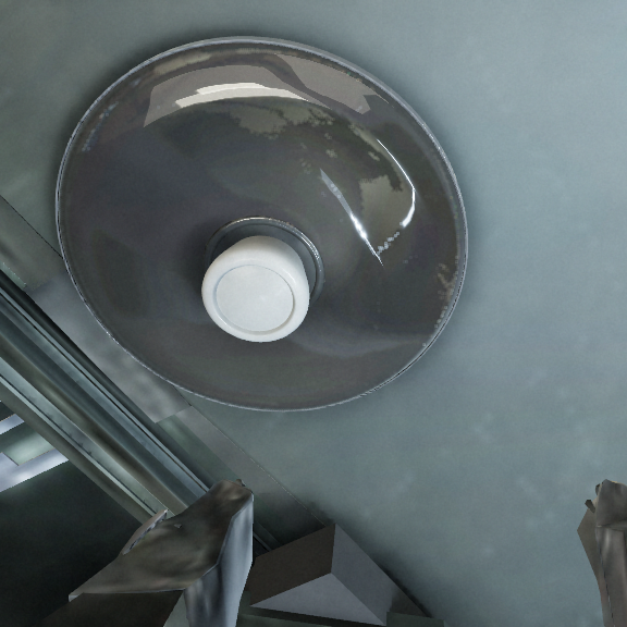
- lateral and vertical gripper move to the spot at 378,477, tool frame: left: 0.010 m; down: 0.102 m
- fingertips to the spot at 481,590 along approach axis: 0.112 m
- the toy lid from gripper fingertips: 0.087 m
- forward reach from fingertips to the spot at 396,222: 0.089 m
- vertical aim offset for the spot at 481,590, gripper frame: down: 0.168 m
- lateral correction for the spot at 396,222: left: 0.003 m
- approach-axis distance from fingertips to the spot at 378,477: 0.110 m
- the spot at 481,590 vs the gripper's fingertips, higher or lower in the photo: lower
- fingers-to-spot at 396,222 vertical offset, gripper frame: up: 0.009 m
